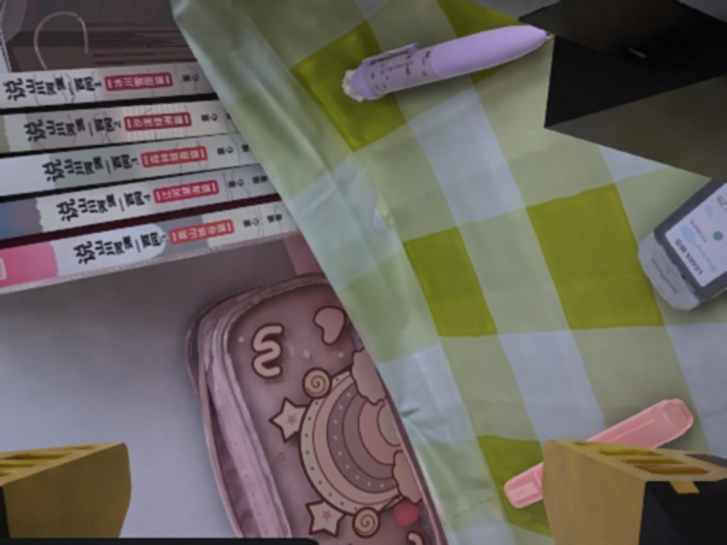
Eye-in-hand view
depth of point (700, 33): 2.4 in
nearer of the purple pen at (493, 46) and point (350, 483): the purple pen at (493, 46)
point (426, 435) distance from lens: 18.6 in
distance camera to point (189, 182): 15.8 in
